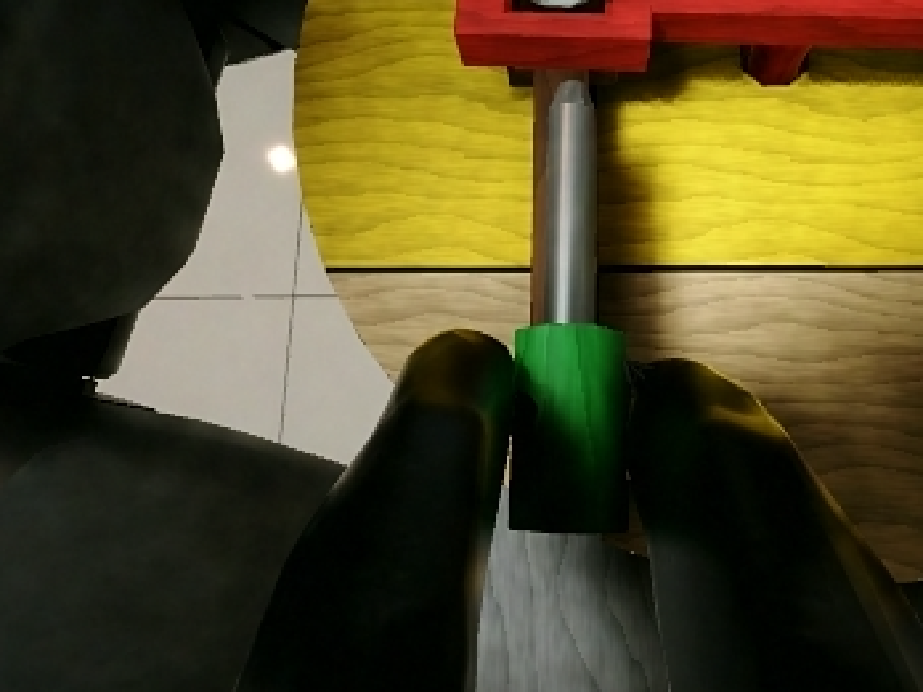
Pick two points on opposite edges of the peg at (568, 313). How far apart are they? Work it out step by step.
Actual size: about 6.3 cm
Opposite edges: (568, 79), (568, 532)
Size in the image = 532 - 79 = 453 px
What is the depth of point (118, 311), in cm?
22.8
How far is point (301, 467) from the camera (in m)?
0.256
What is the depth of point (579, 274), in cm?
10.2
